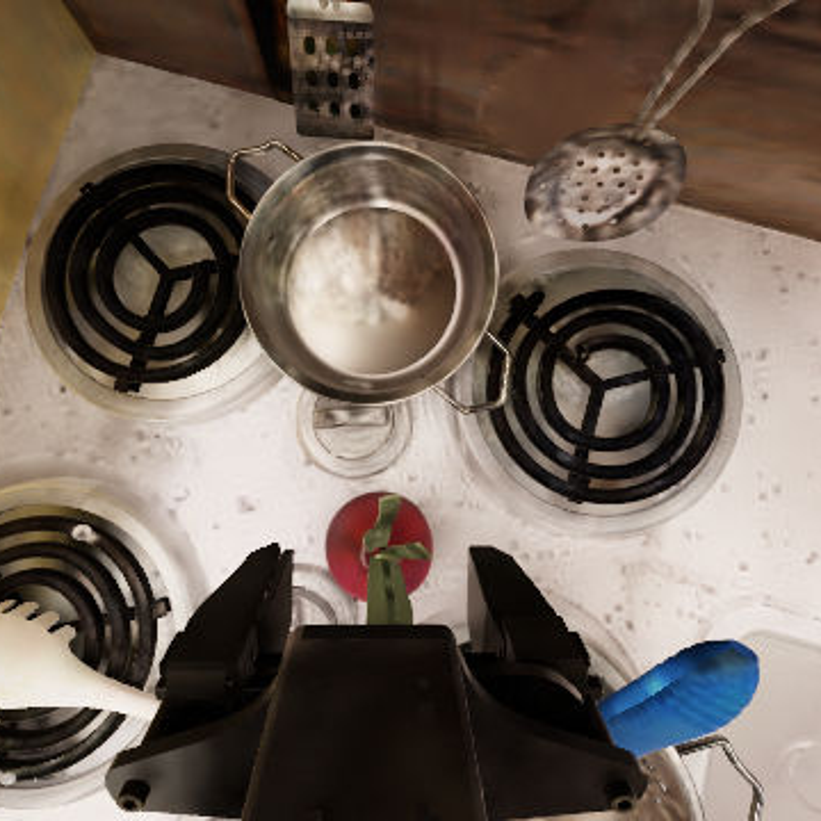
fingertips to the silver pot located at (x=386, y=254): right: 0.2 centimeters, up: 9.5 centimeters, forward: 9.4 centimeters
gripper aim correction toward the silver slotted spatula located at (x=311, y=23): left: 2.0 centimeters, up: 15.9 centimeters
the silver skimmer located at (x=600, y=142) left/right of gripper: right
the radish located at (x=361, y=557) ahead of fingertips along the gripper's pointing direction: 3.7 centimeters
lateral correction for the radish located at (x=361, y=557): left: 0.8 centimeters
approach-axis distance from the fingertips to the silver skimmer located at (x=600, y=142): 3.1 centimeters
camera-to-spot at (x=651, y=356) distance: 20.6 centimeters
the spot at (x=651, y=356) offset from gripper (L/R): right: 11.7 centimeters
